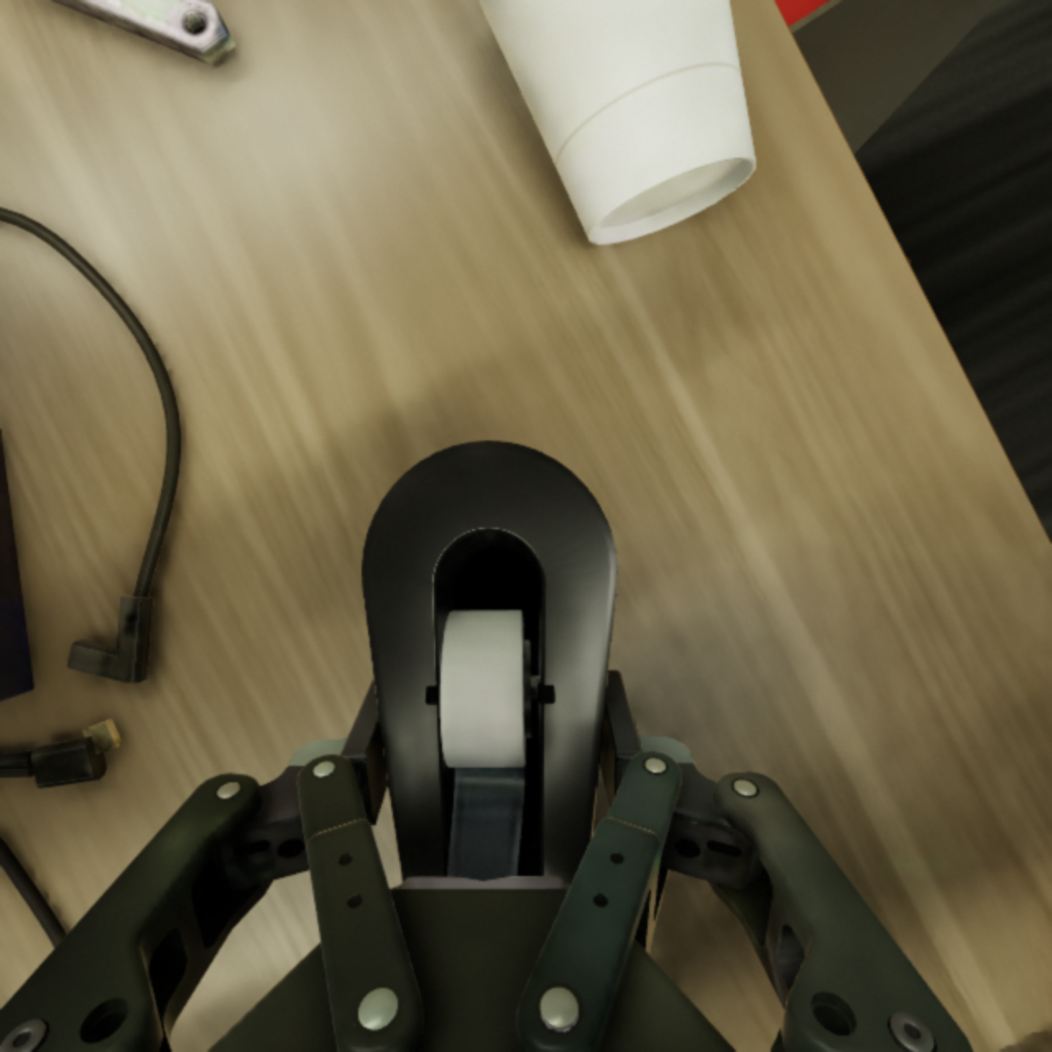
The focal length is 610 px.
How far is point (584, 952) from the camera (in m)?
0.093
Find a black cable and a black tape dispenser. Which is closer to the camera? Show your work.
Black cable: pixel (140, 610), depth ≈ 22.4 cm
Black tape dispenser: pixel (470, 599), depth ≈ 19.4 cm
Compare the depths: 19.4 < 22.4
Answer: black tape dispenser
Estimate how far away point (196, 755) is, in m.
0.234
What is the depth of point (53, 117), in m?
0.235
